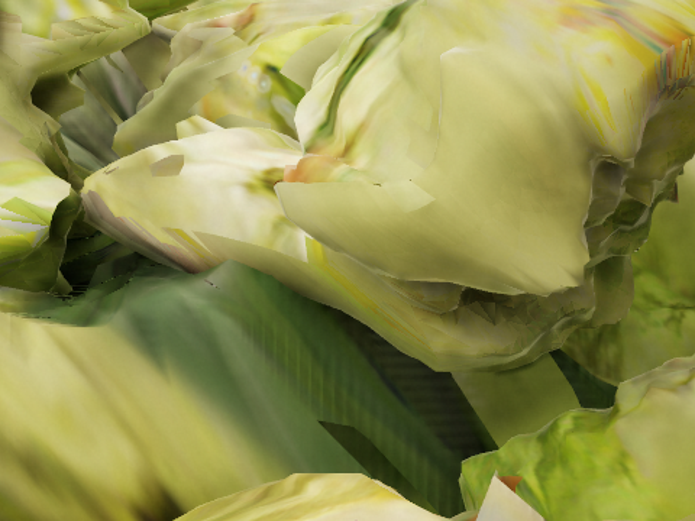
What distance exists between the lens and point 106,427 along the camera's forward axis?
0.245 metres

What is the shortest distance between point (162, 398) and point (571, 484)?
10.8 centimetres

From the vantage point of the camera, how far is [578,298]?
9.80 inches

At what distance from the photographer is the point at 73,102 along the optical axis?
316 mm

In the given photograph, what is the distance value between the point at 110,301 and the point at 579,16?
0.462 feet

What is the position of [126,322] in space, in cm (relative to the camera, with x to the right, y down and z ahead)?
(-5.7, 1.6, 24.7)

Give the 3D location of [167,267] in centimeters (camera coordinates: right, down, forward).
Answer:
(-5.1, 0.2, 27.0)

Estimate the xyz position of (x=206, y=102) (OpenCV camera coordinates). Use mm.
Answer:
(-53, -59, 358)

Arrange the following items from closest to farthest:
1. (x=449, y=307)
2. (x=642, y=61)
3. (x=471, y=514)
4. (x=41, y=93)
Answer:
(x=642, y=61) < (x=449, y=307) < (x=471, y=514) < (x=41, y=93)

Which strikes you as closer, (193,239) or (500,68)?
(500,68)

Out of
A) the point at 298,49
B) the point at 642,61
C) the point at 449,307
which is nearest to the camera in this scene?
the point at 642,61

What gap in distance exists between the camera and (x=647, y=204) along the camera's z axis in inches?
8.65

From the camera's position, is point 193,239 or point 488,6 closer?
point 488,6

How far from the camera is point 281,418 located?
0.852 feet

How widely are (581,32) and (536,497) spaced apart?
0.124 metres

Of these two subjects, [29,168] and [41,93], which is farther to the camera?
[41,93]

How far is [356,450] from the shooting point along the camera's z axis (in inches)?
10.61

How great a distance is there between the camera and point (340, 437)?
0.267 metres

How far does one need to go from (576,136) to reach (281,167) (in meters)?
0.120

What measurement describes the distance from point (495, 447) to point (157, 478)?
10.5cm

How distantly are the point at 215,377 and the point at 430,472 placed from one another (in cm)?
7.7

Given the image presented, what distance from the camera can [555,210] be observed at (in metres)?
0.195

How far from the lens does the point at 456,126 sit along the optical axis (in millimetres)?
184
